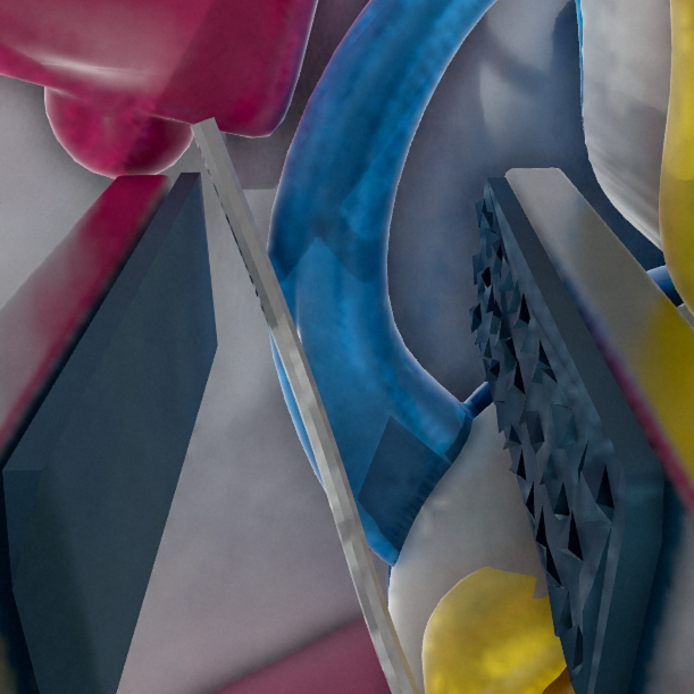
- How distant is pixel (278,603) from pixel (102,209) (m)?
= 0.083
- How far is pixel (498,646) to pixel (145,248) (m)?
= 0.046
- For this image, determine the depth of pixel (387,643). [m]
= 0.075
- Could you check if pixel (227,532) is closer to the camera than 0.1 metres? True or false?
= False.
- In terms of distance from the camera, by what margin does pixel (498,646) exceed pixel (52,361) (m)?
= 0.021
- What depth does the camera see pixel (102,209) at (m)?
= 0.080
